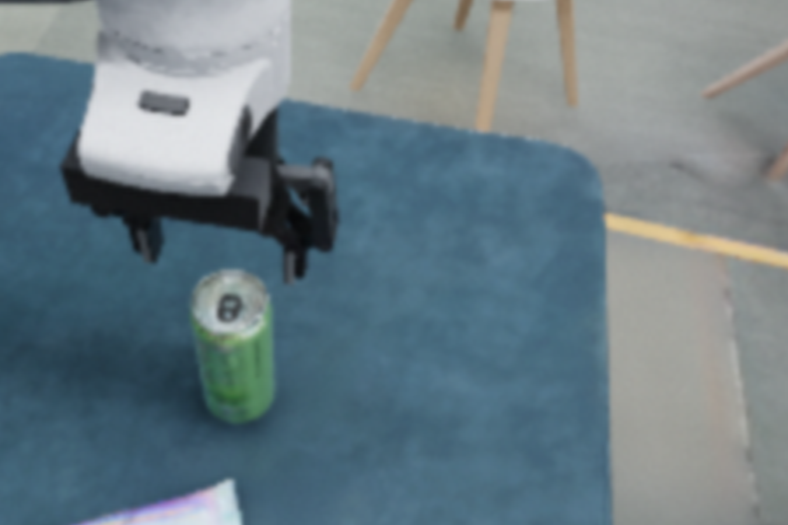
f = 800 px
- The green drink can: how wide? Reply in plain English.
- 5.5 cm or so.
